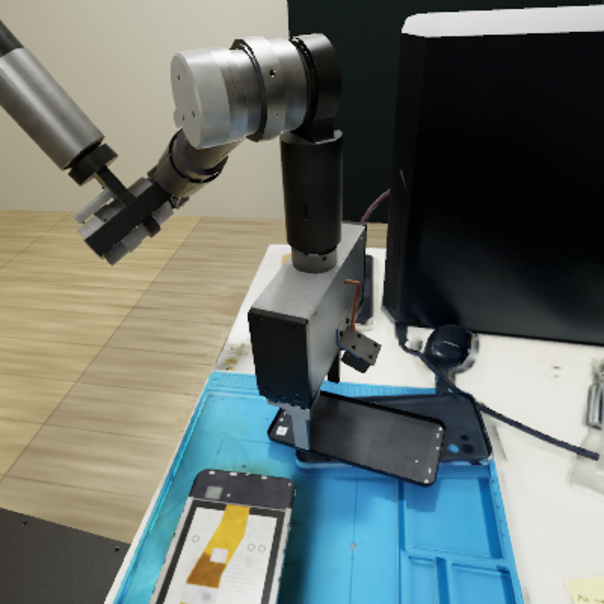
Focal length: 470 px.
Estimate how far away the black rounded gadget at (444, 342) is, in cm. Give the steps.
Actual size ≈ 5.0 cm
Opposite edges: (432, 332), (465, 359)
Size in the image = √((465 - 432)² + (359 - 332)²) = 43 px
Depth = focal length × actual size / size in the image = 470 × 5.0 / 43 = 54.7 cm
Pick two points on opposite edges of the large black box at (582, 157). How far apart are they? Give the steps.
Actual size ≈ 36.1 cm
Opposite edges: (569, 344), (593, 6)
Size in the image = √((593 - 569)² + (344 - 6)²) = 339 px
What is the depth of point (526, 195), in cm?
47.9
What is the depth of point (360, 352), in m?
0.391
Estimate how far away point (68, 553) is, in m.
0.853
